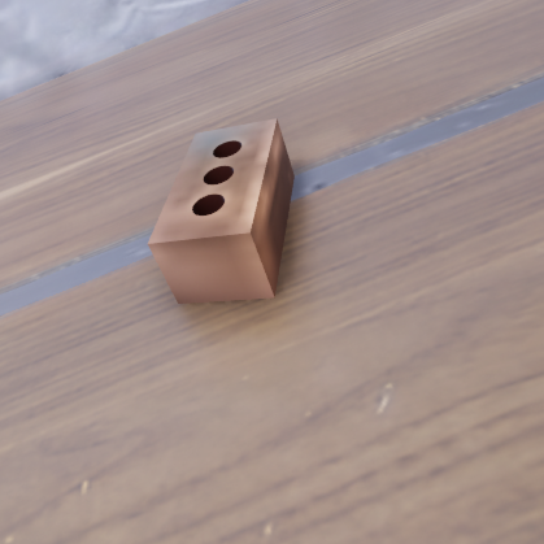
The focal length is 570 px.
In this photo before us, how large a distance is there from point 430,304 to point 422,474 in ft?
0.17

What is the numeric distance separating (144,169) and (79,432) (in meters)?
0.14

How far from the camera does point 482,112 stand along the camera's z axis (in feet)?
0.77

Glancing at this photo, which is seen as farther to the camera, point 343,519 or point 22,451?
point 22,451

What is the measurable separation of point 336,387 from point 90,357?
85 mm

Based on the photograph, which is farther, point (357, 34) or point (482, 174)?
point (357, 34)

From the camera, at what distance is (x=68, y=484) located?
16.0 centimetres

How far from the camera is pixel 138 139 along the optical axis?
0.30m

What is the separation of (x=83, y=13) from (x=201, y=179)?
301mm

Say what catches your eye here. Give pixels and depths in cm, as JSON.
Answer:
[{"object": "small red brick", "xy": [220, 216], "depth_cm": 18.1}]

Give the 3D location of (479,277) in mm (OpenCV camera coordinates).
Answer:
(60, 0, 176)

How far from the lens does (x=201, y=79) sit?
13.41 inches

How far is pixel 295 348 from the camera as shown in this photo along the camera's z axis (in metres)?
0.17

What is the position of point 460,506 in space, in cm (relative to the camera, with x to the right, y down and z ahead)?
(3.9, 4.9, 13.4)

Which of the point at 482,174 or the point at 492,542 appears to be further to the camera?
the point at 482,174

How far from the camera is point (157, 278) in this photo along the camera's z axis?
213 mm

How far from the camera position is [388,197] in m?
0.21

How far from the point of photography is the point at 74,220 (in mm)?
260
